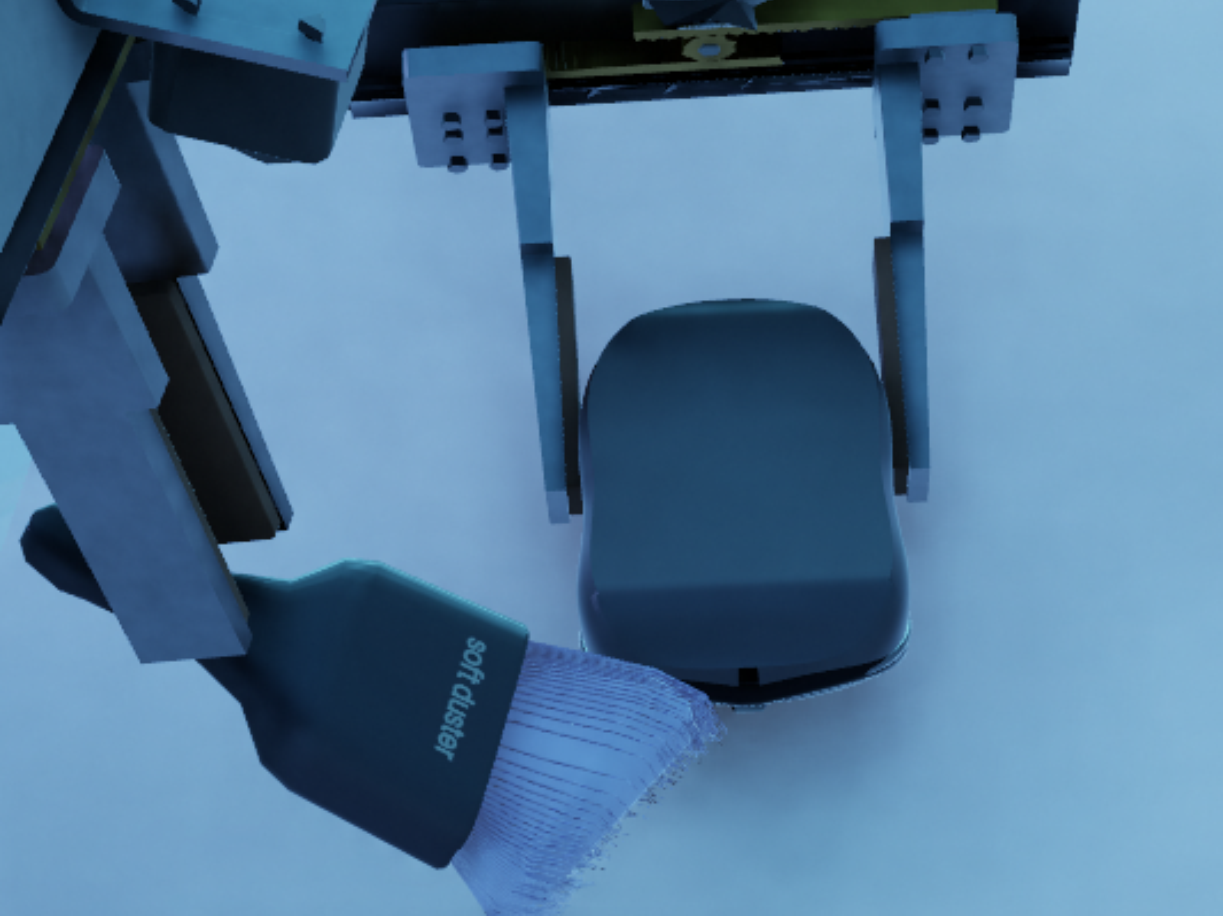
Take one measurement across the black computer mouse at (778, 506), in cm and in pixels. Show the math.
True size ≈ 5.4 cm
Edge pixels: (582, 506), (894, 506)
Size in pixels = 894 − 582 = 312 px
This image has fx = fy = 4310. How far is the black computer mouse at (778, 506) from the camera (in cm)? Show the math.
Distance = focal length × true size / size in pixels = 4310 × 5.4 / 312 = 74.6 cm
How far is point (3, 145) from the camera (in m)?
0.515
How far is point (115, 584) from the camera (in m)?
0.597
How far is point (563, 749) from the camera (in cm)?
62.7
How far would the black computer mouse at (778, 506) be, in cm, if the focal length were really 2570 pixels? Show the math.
Distance = focal length × true size / size in pixels = 2570 × 5.4 / 312 = 44.5 cm
